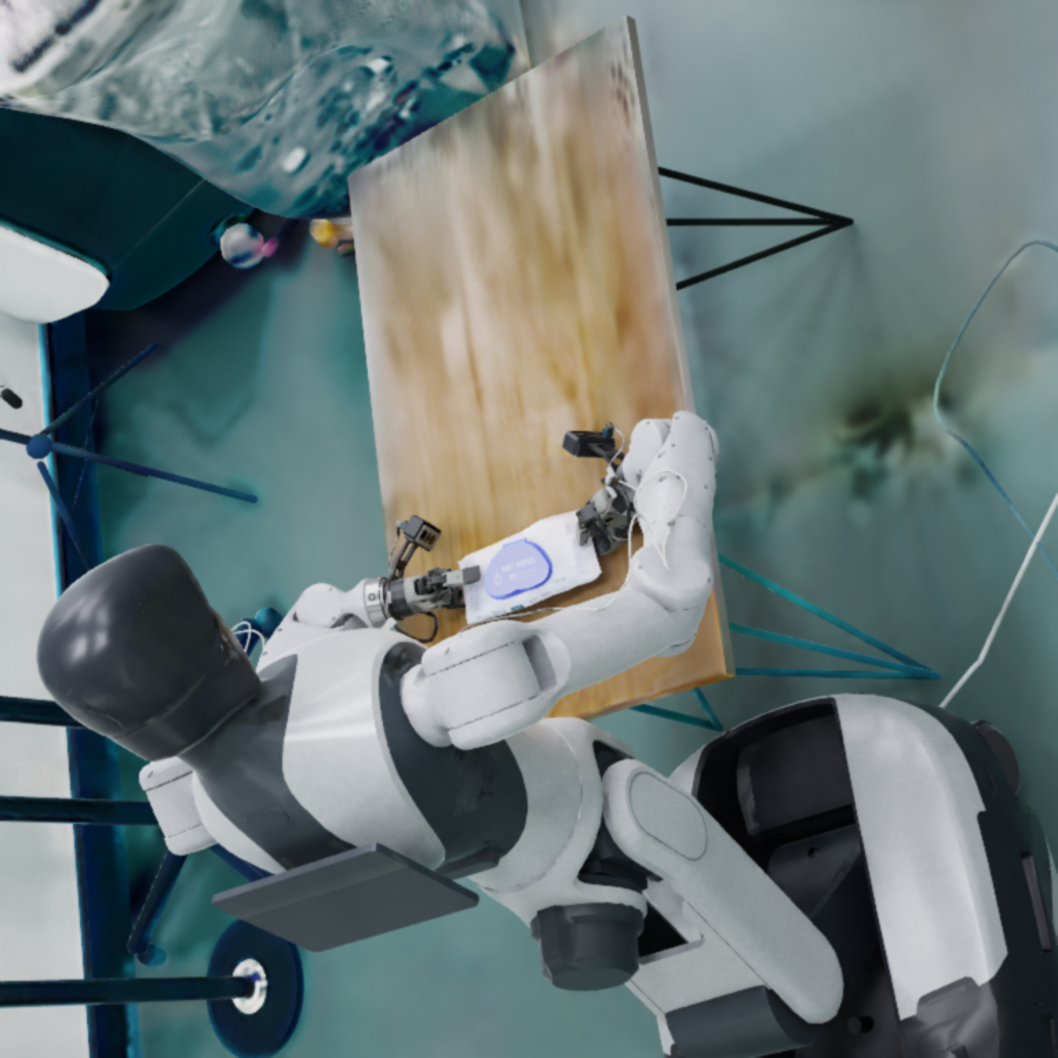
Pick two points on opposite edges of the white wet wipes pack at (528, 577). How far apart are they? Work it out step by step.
True size ≈ 10.6 cm
Endpoints: (512, 536), (538, 601)
Size in pixels = sqrt((538 - 512)^2 + (601 - 536)^2) = 70 px
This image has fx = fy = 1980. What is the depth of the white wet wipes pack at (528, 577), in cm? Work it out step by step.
Depth = focal length * true size / size in pixels = 1980 * 10.6 / 70 = 299.8 cm
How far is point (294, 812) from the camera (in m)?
2.19
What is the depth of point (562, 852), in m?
2.47
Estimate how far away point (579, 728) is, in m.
2.57
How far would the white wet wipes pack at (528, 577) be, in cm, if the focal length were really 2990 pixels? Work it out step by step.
Depth = focal length * true size / size in pixels = 2990 * 10.6 / 70 = 452.8 cm
